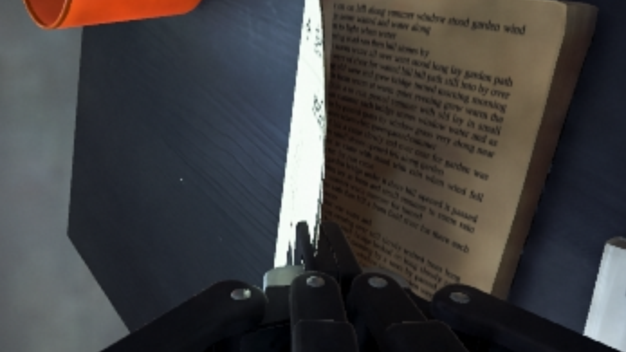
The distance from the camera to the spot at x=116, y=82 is 15 inches.
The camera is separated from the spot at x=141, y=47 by 14 inches.
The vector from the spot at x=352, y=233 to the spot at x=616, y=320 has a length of 4 inches.
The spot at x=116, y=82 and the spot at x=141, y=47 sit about 2 inches from each other.
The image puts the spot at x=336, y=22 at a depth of 8 inches.
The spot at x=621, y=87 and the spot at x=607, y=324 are 3 inches apart.
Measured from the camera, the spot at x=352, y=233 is 9 inches away.
